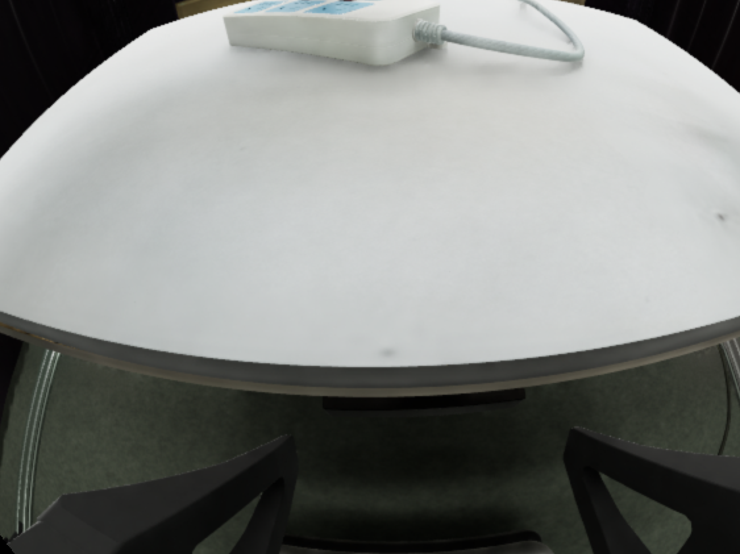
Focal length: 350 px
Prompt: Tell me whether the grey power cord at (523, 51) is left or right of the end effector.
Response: Right

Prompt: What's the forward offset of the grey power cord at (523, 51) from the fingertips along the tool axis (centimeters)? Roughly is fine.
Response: 9 cm

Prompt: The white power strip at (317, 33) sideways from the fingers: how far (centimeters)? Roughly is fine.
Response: 6 cm left

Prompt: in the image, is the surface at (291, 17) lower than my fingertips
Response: No

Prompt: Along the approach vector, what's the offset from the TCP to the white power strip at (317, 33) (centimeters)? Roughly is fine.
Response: 10 cm

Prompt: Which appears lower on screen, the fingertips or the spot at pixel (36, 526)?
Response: The spot at pixel (36, 526)

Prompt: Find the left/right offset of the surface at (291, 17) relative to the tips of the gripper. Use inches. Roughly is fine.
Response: 3 in left

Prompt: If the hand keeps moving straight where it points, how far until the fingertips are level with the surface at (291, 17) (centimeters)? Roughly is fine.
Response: 10 cm

